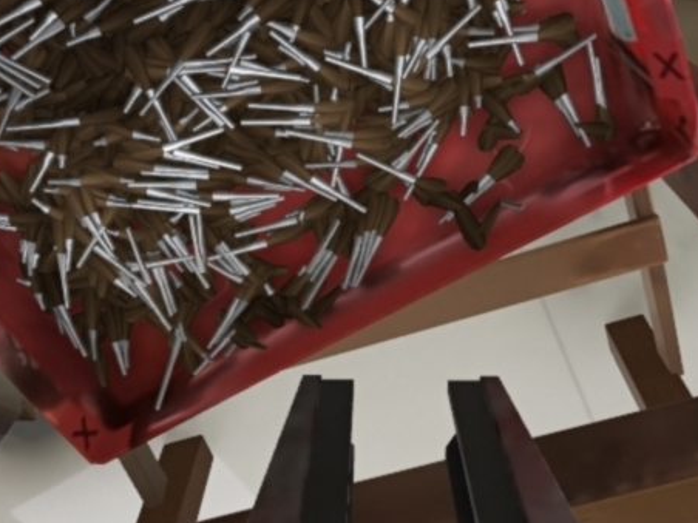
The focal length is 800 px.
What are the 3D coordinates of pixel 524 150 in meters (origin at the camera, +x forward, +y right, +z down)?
(0.392, 0.086, -0.055)

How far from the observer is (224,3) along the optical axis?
0.34m

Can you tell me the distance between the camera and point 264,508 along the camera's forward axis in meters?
0.13

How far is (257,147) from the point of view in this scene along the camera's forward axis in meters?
0.37

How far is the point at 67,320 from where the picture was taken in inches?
15.70

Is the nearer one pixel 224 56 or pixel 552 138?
pixel 224 56

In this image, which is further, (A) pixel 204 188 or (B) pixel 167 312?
(B) pixel 167 312

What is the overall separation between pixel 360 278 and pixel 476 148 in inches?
3.38

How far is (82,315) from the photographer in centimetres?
40.7

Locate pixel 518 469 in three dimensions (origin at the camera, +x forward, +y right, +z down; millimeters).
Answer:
(142, 30, 38)

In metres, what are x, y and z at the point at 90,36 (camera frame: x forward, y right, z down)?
(0.338, -0.107, -0.093)

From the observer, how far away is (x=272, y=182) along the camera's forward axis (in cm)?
37.3

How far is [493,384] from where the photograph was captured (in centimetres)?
17.8

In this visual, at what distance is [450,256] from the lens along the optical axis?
38.3cm

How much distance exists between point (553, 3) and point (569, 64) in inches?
1.14

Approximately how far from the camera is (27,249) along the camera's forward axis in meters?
0.38

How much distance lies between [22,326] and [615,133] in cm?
30.2

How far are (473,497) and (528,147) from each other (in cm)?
28.2

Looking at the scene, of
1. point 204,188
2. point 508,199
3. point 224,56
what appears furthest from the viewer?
point 508,199

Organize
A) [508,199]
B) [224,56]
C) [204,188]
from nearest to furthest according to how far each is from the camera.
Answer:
[224,56], [204,188], [508,199]

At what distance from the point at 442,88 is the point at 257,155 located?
0.296ft

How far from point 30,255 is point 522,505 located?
31.1cm
